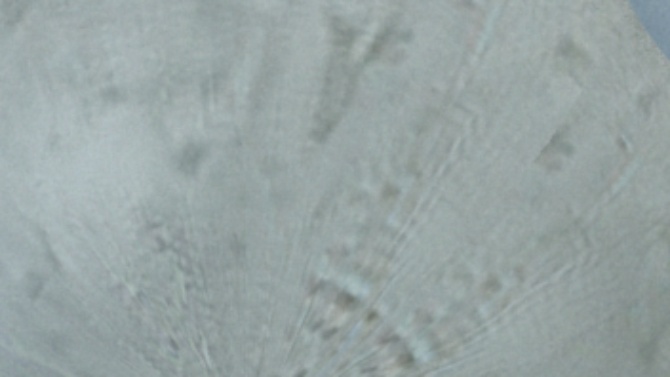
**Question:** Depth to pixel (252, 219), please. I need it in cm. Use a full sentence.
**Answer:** Along the camera's viewing axis, pixel (252, 219) is 11.1 cm out.

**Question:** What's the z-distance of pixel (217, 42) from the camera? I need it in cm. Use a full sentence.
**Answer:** Pixel (217, 42) has a depth from the camera of 11.1 cm.

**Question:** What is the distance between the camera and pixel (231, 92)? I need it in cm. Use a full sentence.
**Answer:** The camera is separated from pixel (231, 92) by 11.0 cm.

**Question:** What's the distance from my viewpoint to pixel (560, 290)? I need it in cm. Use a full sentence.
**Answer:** In this image, the depth of pixel (560, 290) is roughly 11.6 cm.

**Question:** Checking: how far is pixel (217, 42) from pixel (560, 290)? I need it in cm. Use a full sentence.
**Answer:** Measured in 3D, the distance from pixel (217, 42) to pixel (560, 290) is 3.6 cm.

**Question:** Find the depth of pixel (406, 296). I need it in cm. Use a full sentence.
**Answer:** From the viewpoint of this photo, pixel (406, 296) is 11.2 cm away.

